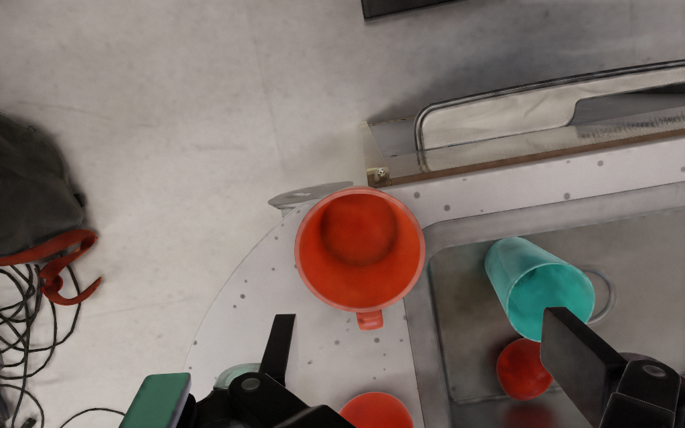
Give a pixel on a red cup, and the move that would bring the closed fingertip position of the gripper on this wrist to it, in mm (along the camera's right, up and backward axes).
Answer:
[360,235], offset (-17, 26, -72)

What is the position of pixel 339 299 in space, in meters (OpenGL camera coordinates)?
(-0.001, -0.040, -0.213)

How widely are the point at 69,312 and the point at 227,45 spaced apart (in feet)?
1.960

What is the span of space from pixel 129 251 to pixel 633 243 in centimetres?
80.6

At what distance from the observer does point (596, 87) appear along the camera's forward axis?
34.5 cm

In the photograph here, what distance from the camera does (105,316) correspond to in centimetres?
88.5

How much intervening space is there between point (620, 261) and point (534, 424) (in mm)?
127

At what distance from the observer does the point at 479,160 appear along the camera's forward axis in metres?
0.251

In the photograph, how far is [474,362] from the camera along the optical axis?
33.5 cm

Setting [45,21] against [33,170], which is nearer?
[33,170]

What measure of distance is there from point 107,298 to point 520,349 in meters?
0.810

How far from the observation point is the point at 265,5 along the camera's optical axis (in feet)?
2.413

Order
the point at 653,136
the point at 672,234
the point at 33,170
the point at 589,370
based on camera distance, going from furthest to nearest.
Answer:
the point at 33,170 → the point at 672,234 → the point at 653,136 → the point at 589,370

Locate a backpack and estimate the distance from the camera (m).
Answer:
[41,186], 0.676 m

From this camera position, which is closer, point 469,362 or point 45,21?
point 469,362

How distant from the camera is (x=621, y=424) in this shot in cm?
8.6

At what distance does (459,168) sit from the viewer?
0.799ft

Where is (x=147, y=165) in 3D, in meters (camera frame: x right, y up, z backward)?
(-0.347, 0.086, -0.807)

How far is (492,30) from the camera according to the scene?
28.96 inches
